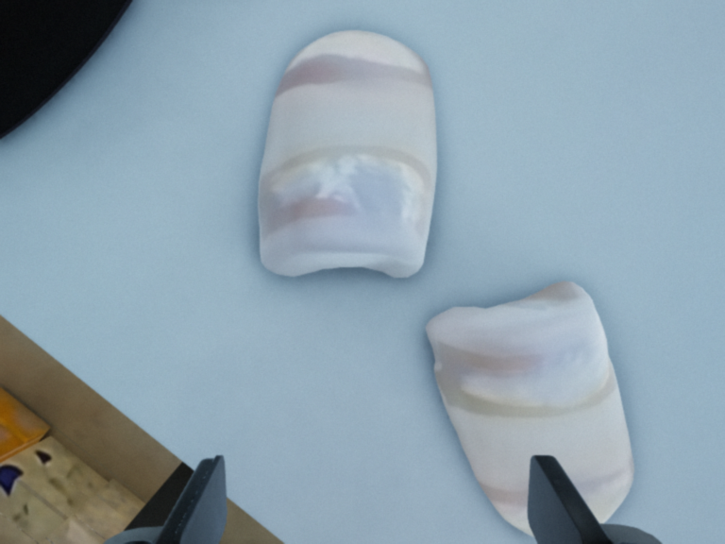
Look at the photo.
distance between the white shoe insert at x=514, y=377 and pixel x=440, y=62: 145 millimetres.
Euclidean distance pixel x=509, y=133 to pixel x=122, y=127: 176 millimetres.
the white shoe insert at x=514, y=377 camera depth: 203 millimetres.
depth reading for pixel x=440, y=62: 241 millimetres.
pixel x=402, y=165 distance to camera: 216 millimetres.
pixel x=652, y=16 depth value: 246 millimetres.
